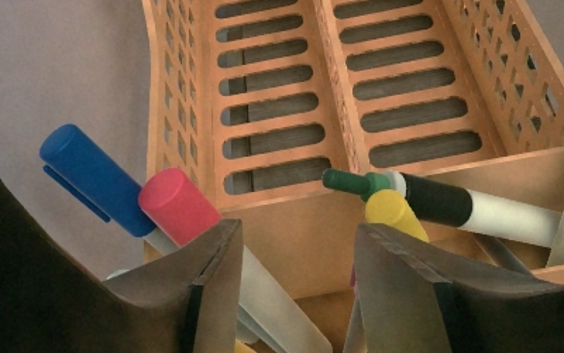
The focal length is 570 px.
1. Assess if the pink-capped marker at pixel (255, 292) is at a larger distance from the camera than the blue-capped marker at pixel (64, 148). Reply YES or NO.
YES.
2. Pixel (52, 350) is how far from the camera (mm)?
Looks like 30 mm.
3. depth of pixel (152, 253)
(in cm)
About 20.2 cm.
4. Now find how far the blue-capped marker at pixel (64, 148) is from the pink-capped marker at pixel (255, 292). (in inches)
It's about 3.4 in.
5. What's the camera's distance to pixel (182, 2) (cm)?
Maybe 33.6 cm.
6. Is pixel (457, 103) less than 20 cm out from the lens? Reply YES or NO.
NO.
